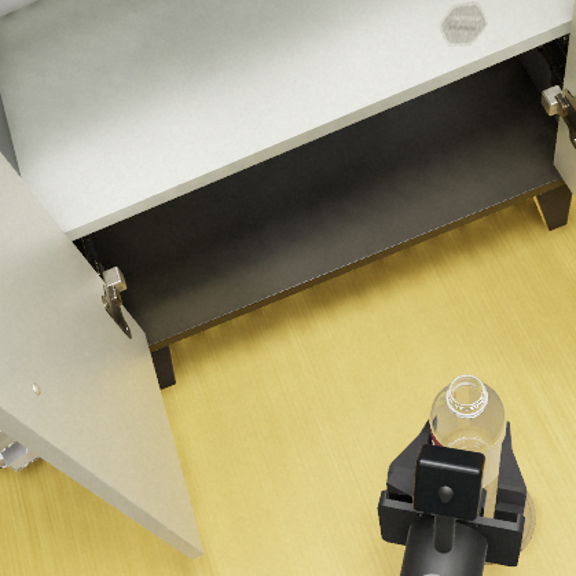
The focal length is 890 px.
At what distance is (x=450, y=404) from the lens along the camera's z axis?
0.609m

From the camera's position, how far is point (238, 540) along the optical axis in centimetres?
85.0

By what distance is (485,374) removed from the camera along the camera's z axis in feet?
2.896

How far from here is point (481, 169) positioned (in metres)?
0.868

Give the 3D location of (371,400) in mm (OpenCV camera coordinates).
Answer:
(85, 116, 893)

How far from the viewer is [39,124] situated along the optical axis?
76.5 centimetres

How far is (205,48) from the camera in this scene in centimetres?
76.6

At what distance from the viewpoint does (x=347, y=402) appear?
89.8 centimetres

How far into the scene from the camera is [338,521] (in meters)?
0.840

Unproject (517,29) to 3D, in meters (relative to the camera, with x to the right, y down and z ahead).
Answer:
(0.174, -0.193, 0.708)

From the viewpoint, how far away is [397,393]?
89.1cm

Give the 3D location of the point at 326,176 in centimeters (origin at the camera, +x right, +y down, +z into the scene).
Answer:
(3.8, -10.7, 90.1)
